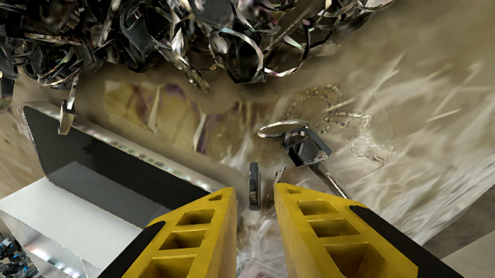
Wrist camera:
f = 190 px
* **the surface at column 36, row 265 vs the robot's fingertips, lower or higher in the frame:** lower
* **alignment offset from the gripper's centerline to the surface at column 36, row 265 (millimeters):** left: 258; down: 176
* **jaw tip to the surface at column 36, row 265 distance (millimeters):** 318
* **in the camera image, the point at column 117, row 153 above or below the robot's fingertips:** above
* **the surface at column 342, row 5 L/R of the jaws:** right
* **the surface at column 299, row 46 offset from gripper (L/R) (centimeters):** right: 1.9
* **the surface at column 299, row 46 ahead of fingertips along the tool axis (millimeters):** 20
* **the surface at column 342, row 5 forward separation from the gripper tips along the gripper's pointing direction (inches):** 0.5
